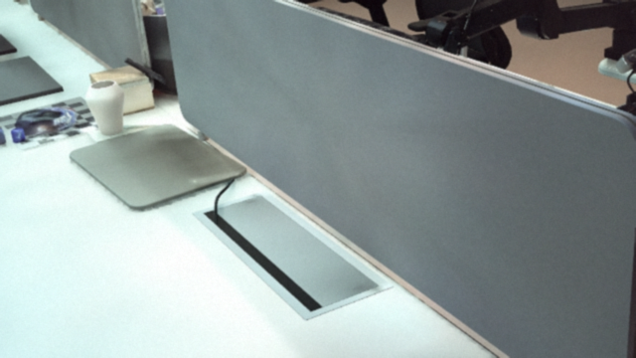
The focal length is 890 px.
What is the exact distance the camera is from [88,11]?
7.514 ft

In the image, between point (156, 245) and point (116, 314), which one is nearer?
point (116, 314)

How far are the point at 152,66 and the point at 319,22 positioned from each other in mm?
893

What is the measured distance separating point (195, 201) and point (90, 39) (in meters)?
1.02

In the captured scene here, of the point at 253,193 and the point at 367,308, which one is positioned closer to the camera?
the point at 367,308

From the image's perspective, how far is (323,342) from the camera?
1.09m

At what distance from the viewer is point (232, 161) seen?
1625 millimetres

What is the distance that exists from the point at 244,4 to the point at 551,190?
69.7 centimetres

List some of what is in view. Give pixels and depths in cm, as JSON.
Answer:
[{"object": "dark grey slab", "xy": [19, 80], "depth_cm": 224.3}, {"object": "white vase", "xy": [107, 115], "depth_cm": 178.5}, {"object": "shut laptop", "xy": [177, 165], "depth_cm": 163.1}]

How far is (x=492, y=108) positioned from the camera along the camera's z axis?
904 millimetres

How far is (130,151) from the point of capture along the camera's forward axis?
5.632 ft

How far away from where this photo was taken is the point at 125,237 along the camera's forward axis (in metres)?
1.41

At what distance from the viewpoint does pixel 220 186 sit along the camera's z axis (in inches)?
61.16

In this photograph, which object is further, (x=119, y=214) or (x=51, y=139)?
(x=51, y=139)

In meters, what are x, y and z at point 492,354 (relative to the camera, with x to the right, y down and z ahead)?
(0.203, 0.204, 1.038)

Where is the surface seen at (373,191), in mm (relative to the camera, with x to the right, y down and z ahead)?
(73, 16, 1179)

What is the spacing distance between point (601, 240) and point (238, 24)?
79.6 cm

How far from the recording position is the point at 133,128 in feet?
6.04
